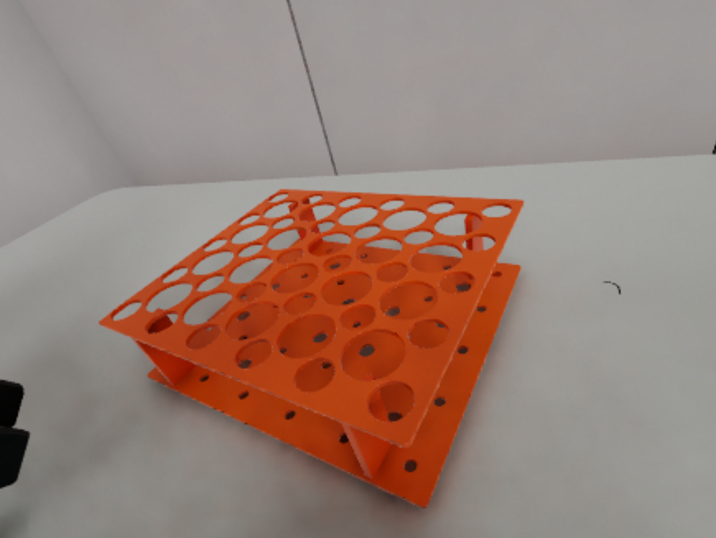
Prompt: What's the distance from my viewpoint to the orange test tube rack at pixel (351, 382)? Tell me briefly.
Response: 15.0cm, roughly.

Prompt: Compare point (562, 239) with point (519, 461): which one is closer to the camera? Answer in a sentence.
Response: The nearer one is point (519, 461).

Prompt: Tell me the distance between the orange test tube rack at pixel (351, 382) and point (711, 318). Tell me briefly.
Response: Best guess: 20.4cm.

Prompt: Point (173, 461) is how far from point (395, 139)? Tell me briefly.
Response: Close to 40.0cm.

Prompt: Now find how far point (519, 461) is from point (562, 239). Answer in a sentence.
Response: I'd say 18.4cm.

